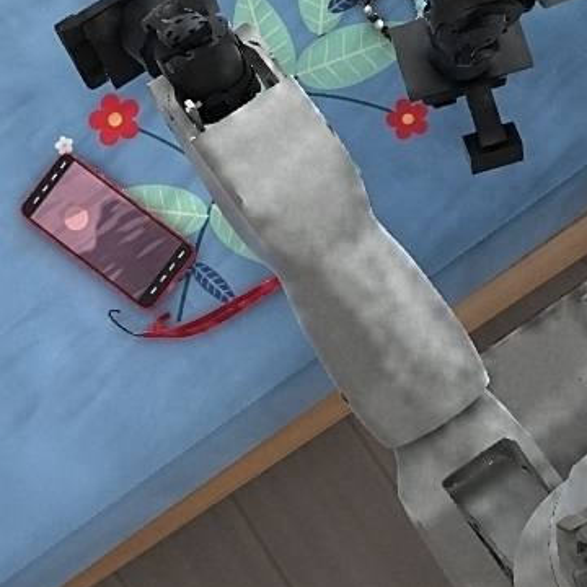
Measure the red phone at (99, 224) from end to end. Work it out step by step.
Actual span ~ 16.5 cm
Edges: (41, 179), (175, 283)
Span in pixels = sqrt((175 - 41)**2 + (283 - 179)**2) = 170 px
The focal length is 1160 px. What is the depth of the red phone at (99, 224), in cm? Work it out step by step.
Depth = focal length * actual span / span in pixels = 1160 * 16.5 / 170 = 112.6 cm
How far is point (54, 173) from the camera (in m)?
1.092
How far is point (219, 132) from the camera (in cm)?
84.6
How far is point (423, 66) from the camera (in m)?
0.945
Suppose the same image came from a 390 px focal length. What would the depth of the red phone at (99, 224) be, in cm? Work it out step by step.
Depth = focal length * actual span / span in pixels = 390 * 16.5 / 170 = 37.9 cm
